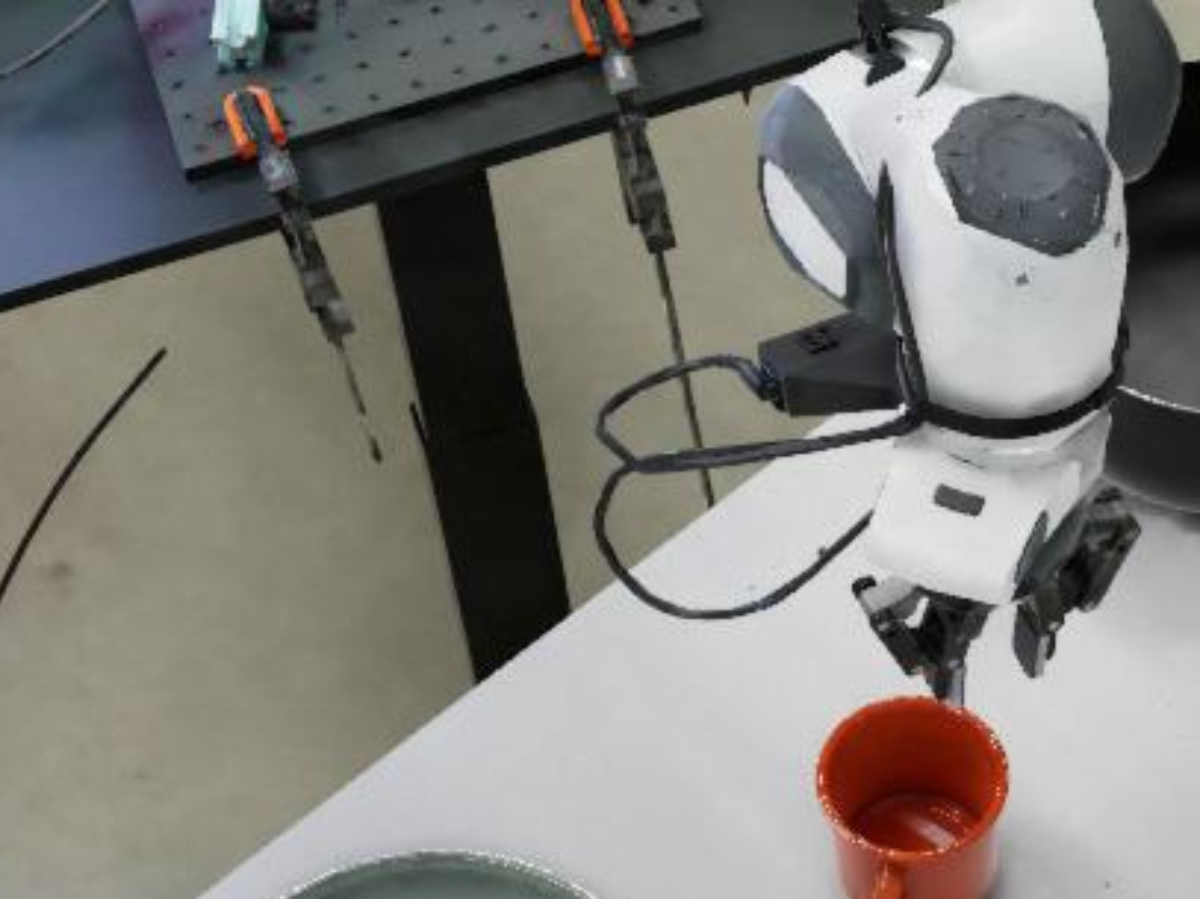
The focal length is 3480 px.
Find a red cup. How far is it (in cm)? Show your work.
Location: (924, 812)
Edges: (834, 851), (1007, 765)
Apparent span = √((1007 - 834)² + (851 - 765)²) = 193 px
Actual span ≈ 9.5 cm
Depth = focal length × actual span / apparent span = 3480 × 9.5 / 193 = 171.3 cm
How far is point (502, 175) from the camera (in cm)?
321.7
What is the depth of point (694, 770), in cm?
175.4
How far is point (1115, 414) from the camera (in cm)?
175.5
